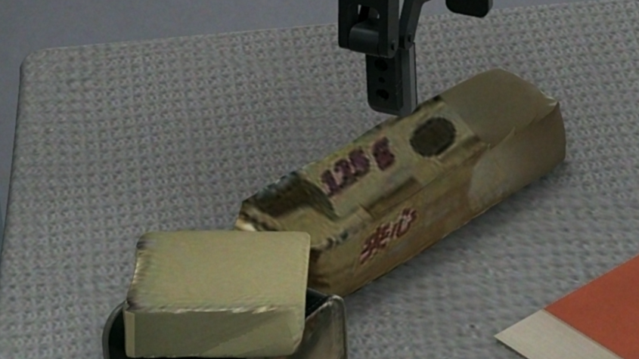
Question: Please report the distance between the lens and pixel x=616, y=276. In feet, please.
Answer: 5

Question: Estimate how far from the lens the gold snack package at pixel x=433, y=161 is. In feet, please.
Answer: 5

Question: What's the straight distance from pixel x=395, y=0 over to pixel x=573, y=351 in feet?
Answer: 1

